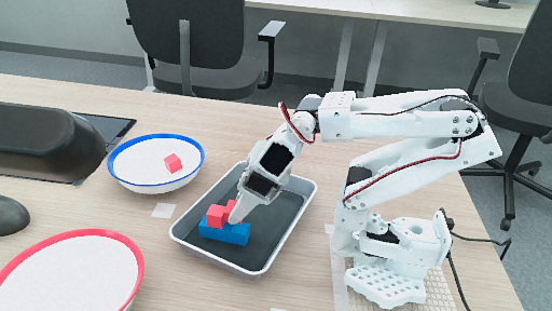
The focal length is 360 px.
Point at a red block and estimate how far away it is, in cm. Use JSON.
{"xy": [215, 215], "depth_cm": 44.4}
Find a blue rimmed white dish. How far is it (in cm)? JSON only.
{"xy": [141, 174], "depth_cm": 56.8}
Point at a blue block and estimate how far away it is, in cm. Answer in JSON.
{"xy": [205, 230], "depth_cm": 45.9}
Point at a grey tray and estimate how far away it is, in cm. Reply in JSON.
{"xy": [188, 224], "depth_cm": 47.4}
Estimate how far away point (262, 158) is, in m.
0.357
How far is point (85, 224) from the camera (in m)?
0.479
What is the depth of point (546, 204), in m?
1.779
